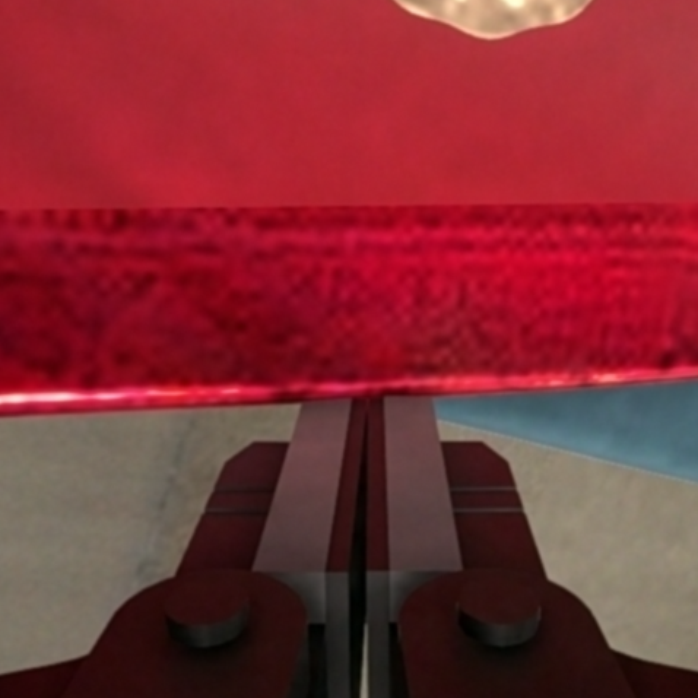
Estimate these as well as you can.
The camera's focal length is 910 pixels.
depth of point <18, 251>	0.080 m.
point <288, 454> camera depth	0.081 m.
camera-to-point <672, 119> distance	0.096 m.
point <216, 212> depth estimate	0.084 m.
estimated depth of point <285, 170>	0.085 m.
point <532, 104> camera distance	0.091 m.
